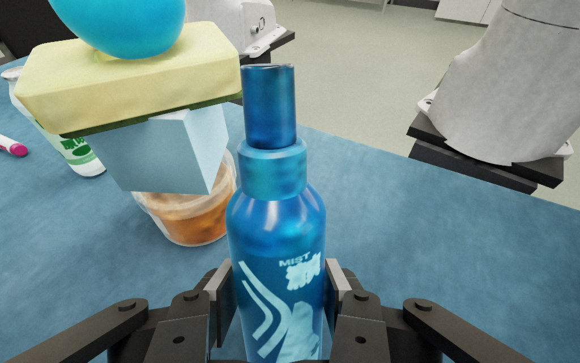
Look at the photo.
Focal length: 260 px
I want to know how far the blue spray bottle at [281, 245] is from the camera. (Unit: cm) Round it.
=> About 9 centimetres.
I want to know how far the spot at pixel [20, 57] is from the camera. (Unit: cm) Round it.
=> About 80 centimetres.
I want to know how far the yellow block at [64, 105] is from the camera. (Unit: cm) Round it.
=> About 13 centimetres.
